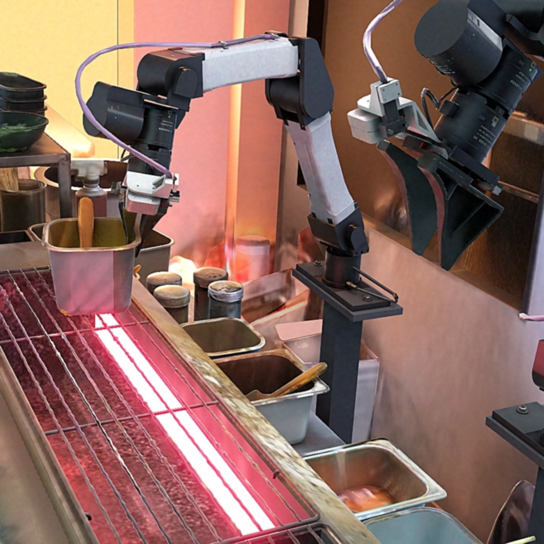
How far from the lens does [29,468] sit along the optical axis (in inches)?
41.04

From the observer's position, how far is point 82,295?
1.317 meters

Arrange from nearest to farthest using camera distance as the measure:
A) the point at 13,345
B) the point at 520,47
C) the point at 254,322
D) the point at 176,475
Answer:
the point at 520,47 → the point at 176,475 → the point at 13,345 → the point at 254,322

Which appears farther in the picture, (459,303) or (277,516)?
(459,303)

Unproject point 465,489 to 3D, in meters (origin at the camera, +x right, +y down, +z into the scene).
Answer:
(0.522, 0.585, 2.586)

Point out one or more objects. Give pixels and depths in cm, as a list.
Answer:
- metal grate (239, 473): 98.9 cm

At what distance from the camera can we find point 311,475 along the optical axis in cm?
108.3

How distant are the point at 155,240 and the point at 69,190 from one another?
39.3cm

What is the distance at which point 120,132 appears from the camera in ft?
4.135

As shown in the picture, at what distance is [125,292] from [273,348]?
5.708 ft

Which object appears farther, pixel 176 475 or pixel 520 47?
pixel 176 475

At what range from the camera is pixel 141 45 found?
1315 millimetres

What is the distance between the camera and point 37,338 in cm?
127.4

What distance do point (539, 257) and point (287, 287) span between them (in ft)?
3.904

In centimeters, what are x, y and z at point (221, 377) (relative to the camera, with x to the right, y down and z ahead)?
(-6.8, 14.3, 129.1)

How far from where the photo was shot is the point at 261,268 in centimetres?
330.9

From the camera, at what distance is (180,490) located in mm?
1321

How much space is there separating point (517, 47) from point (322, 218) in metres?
0.710
